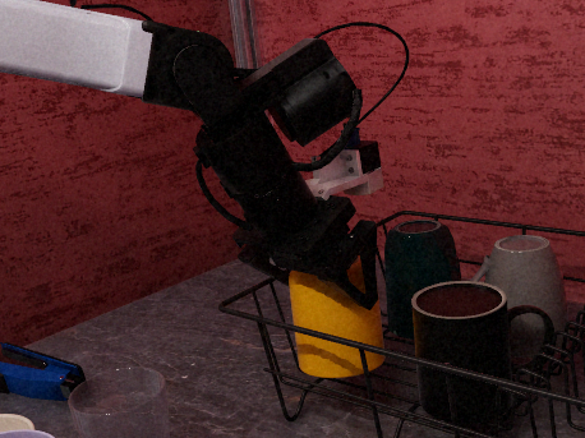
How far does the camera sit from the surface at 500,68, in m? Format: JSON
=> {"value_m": 0.930}
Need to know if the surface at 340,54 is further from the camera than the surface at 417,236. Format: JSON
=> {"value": true}
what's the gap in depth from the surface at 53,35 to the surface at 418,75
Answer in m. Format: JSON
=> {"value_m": 0.476}
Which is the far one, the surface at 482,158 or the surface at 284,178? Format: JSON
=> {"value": "surface at 482,158"}
